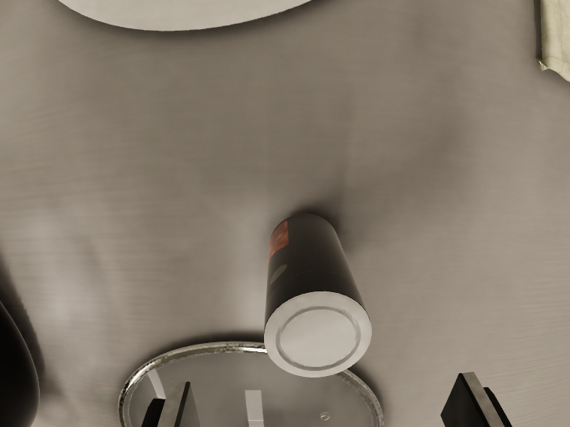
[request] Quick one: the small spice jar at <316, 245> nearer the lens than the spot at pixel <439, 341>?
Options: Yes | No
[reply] Yes
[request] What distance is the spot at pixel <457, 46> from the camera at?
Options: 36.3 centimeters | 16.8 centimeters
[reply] 16.8 centimeters
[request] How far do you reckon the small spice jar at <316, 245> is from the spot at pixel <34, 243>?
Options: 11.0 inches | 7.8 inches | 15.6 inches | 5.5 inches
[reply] 7.8 inches
